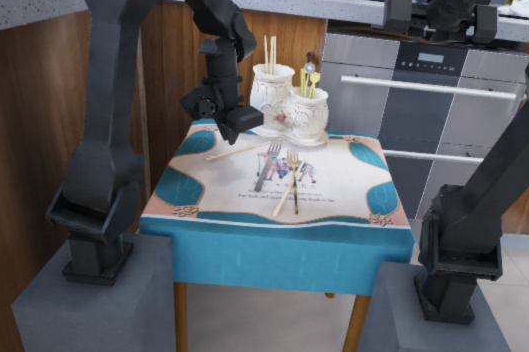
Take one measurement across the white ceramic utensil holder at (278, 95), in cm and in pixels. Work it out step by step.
Actual size ≈ 16.8 cm
Opposite edges: (289, 68), (289, 140)
Size in the image = 140 - 68 = 72 px
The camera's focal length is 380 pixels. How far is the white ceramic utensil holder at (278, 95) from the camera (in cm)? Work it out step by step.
Distance from the camera = focal length * actual size / size in the image = 380 * 16.8 / 72 = 88.7 cm
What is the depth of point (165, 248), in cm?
55.1
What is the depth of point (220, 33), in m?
0.652
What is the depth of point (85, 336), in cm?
46.4
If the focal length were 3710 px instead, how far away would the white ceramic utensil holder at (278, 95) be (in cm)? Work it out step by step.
Distance from the camera = focal length * actual size / size in the image = 3710 * 16.8 / 72 = 865.7 cm
